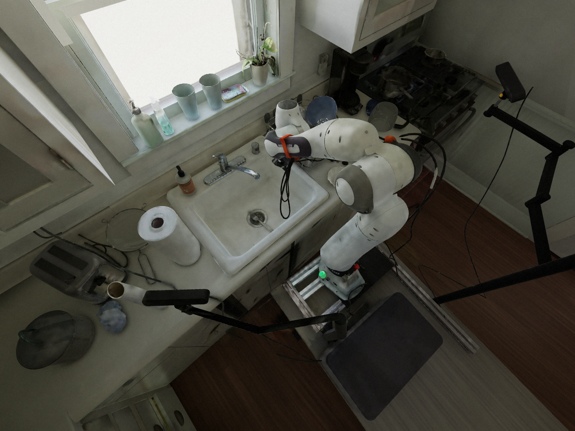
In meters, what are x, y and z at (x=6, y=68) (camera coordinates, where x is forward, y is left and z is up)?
(0.475, 0.544, 0.285)

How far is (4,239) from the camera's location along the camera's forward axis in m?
0.581

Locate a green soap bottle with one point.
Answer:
(145, 132)

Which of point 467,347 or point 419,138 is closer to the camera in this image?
point 467,347

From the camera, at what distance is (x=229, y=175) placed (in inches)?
50.34

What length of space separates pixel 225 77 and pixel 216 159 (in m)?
0.396

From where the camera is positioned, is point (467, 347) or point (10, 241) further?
point (467, 347)

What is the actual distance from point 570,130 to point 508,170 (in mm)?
443

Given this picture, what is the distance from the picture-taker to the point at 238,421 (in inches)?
59.81

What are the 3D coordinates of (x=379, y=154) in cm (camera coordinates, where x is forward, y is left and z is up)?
(56.6, -21.3, 14.2)

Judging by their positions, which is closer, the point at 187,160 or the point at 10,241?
the point at 10,241

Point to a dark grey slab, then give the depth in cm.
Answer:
(377, 378), 84.6 cm

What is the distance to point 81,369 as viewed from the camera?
2.851ft

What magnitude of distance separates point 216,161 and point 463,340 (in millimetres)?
1421

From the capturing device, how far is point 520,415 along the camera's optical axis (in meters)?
0.947

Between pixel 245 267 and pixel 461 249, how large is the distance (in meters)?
1.971

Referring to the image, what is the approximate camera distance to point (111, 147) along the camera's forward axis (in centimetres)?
91.9

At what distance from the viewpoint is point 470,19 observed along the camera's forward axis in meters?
1.635

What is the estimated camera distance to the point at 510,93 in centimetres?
76.2
